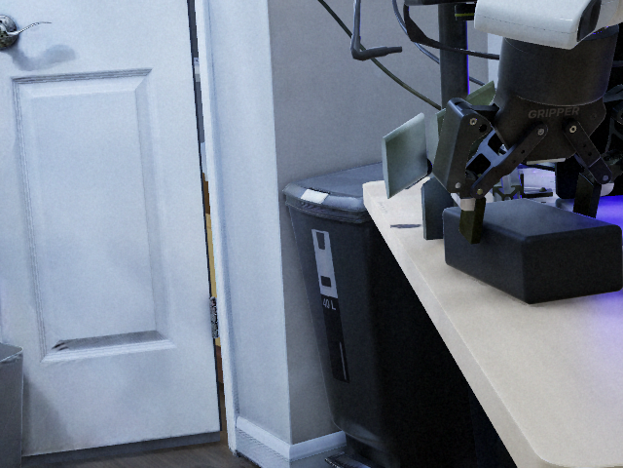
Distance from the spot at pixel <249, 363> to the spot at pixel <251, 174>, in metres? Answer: 0.41 metres or so.
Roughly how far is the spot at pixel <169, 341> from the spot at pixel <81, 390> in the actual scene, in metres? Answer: Best guess: 0.22 metres.
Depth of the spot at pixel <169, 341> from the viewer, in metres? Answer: The spot at pixel <169, 341> sits about 2.48 metres away.
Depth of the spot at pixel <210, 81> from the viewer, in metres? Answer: About 2.32 metres from the camera.
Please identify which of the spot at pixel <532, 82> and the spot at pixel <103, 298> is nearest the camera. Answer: I'd say the spot at pixel <532, 82>.
